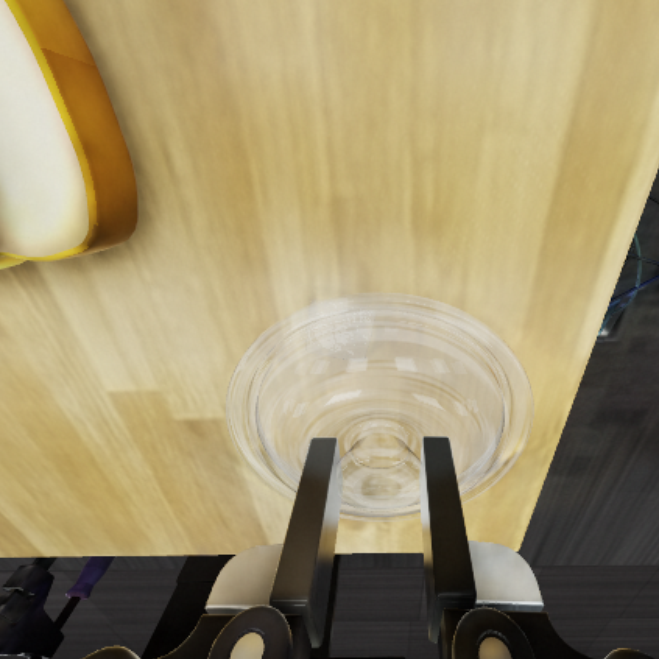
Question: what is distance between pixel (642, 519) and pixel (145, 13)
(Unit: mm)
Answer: About 2024 mm

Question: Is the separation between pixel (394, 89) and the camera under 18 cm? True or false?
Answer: True

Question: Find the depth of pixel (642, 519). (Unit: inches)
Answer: About 43.7 in

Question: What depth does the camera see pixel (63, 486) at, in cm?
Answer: About 22.1 cm

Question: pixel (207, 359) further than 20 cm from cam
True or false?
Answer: False

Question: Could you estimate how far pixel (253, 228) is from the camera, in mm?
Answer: About 127 mm

